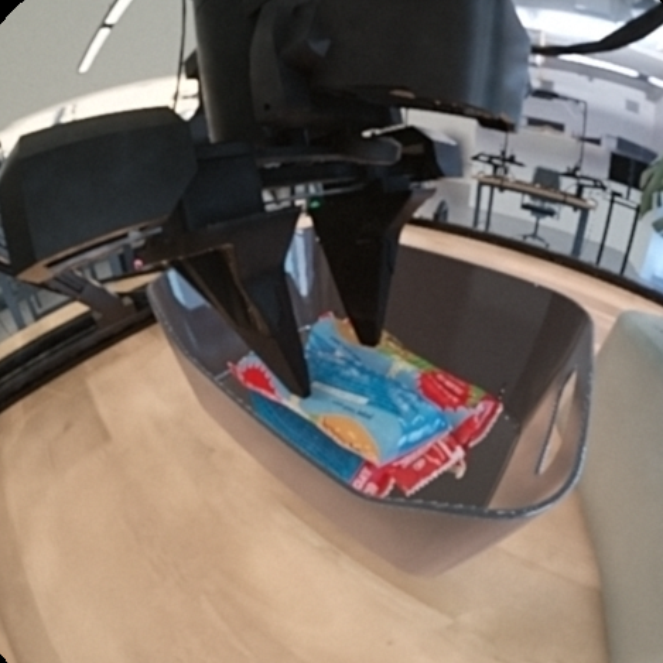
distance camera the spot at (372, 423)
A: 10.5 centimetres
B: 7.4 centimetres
A: 10.5 centimetres
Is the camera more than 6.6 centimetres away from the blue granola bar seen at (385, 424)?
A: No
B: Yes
B: Yes
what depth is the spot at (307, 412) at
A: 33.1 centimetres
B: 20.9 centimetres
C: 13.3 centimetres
C: 13.3 centimetres
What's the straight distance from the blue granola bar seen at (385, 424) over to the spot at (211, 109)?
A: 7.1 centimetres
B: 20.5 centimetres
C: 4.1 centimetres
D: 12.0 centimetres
D: 12.0 centimetres
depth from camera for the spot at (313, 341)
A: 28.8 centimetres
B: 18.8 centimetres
B: 18.8 centimetres
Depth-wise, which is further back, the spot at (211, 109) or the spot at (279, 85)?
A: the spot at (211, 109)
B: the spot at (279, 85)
A: the spot at (211, 109)
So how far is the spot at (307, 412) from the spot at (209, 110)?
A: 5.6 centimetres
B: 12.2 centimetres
B: 12.2 centimetres
